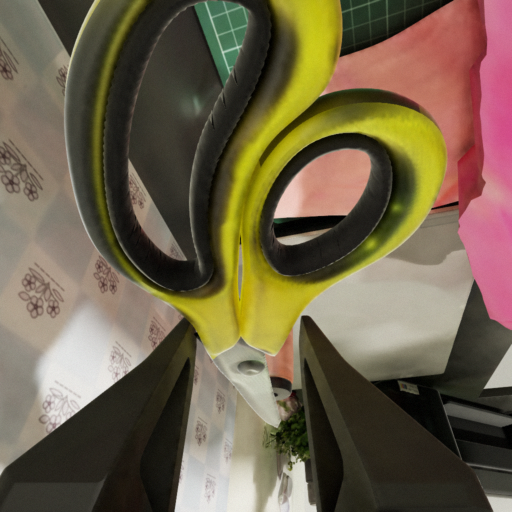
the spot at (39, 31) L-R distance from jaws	4.8 inches left.
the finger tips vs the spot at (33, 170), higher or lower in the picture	Lower.
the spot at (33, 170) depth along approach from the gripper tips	3.4 inches.
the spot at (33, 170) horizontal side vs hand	Left.
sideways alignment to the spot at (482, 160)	4.6 inches right.
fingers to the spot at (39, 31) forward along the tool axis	6.0 inches.
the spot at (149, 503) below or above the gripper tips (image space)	Below.
